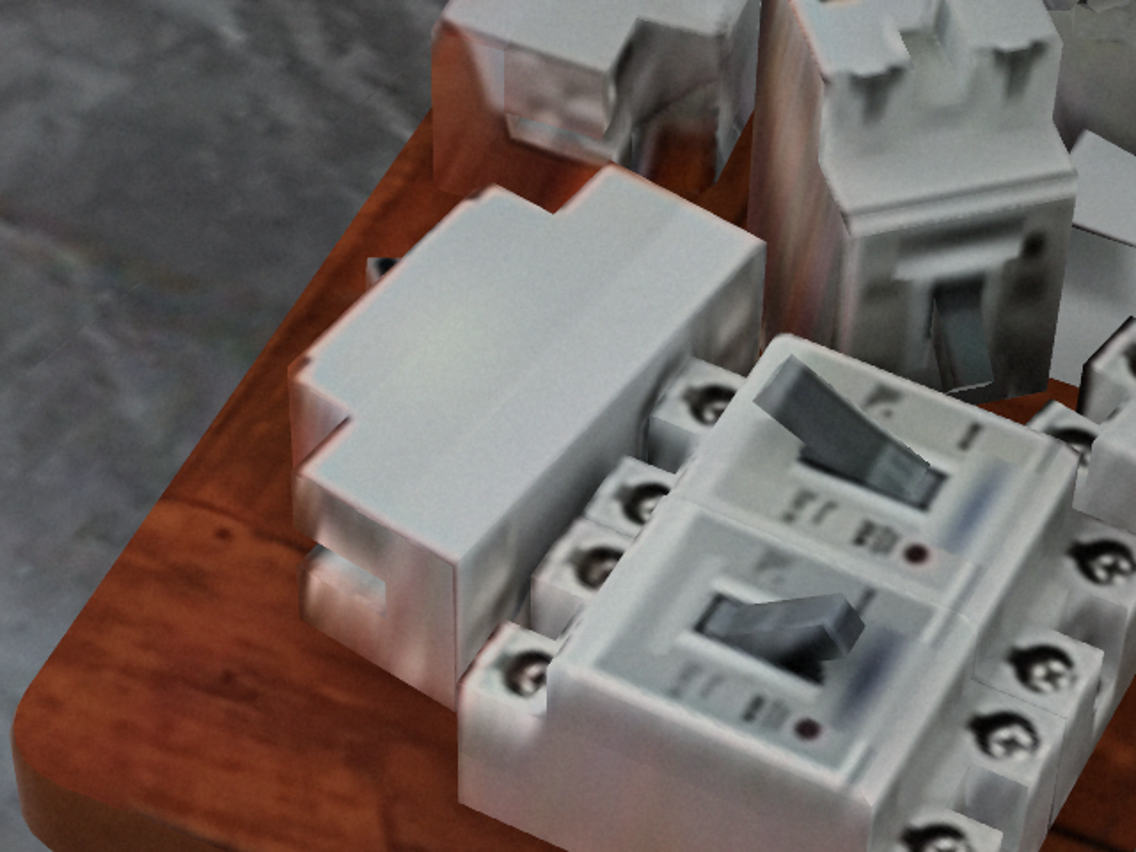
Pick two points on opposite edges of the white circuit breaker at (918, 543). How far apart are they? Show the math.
True span ≈ 7.4 cm
Edges: (674, 378), (1128, 685)
Apparent span = √((1128 - 674)² + (685 - 378)²) = 548 px
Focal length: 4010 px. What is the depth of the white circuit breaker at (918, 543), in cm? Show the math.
Depth = focal length · true span / apparent span = 4010 · 7.4 / 548 = 54.1 cm
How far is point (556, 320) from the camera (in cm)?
55.2
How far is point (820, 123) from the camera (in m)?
0.533
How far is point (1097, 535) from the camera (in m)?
0.535
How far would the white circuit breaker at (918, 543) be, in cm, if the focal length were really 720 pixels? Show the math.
Depth = focal length · true span / apparent span = 720 · 7.4 / 548 = 9.7 cm
